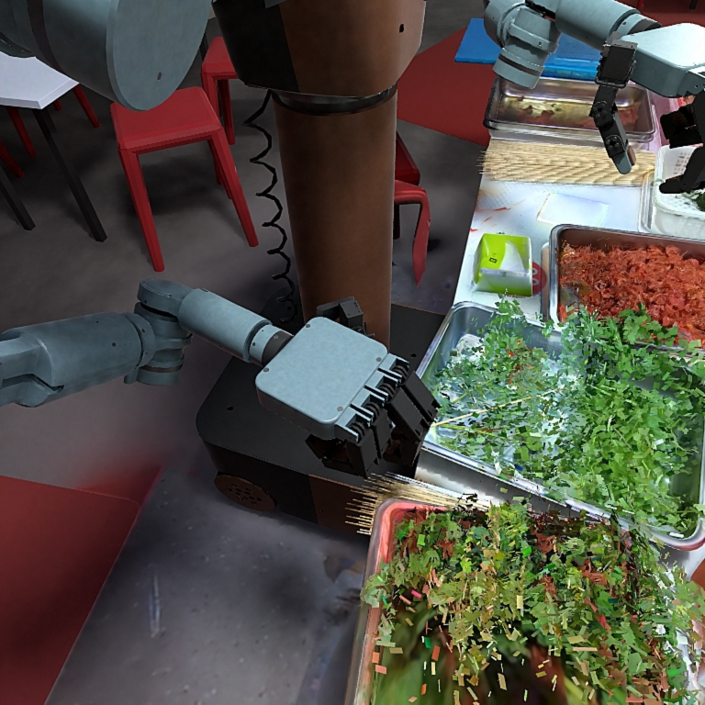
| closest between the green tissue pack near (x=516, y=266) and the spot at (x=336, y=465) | the spot at (x=336, y=465) |
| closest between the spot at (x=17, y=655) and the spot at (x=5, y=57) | the spot at (x=17, y=655) |
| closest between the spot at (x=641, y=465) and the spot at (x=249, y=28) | the spot at (x=249, y=28) |
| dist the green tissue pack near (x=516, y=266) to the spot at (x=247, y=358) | 0.480 meters |
